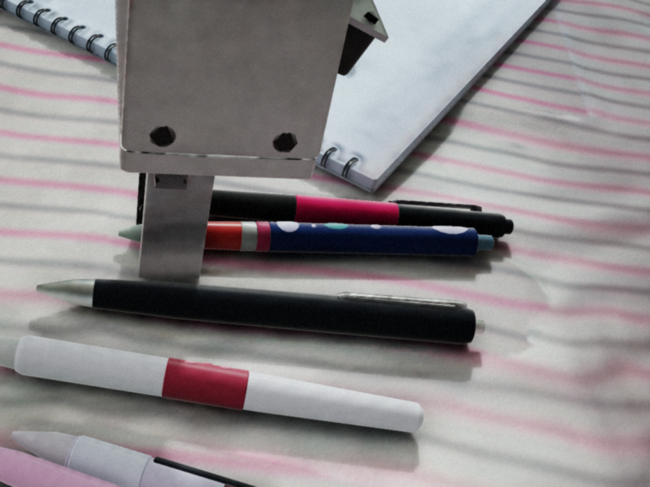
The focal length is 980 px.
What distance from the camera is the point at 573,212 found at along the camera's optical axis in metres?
0.403

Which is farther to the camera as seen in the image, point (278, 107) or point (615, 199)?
point (615, 199)

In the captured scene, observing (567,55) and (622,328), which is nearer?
(622,328)

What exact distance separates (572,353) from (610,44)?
0.822 feet

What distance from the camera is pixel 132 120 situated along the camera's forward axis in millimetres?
205

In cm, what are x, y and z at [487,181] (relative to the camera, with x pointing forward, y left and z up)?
(41.4, -6.9, 2.6)

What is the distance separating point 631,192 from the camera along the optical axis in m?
0.422

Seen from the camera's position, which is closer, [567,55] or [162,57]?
[162,57]

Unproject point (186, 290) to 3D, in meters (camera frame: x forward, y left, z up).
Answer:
(0.310, 0.044, -0.015)

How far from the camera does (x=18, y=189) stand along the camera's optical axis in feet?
1.158

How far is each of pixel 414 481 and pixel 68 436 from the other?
9.8cm

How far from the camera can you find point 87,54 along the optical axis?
0.425m

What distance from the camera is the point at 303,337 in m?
0.321

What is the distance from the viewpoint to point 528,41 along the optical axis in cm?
51.1

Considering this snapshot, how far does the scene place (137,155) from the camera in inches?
8.32

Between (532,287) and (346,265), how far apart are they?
0.069m

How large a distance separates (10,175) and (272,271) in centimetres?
10.4
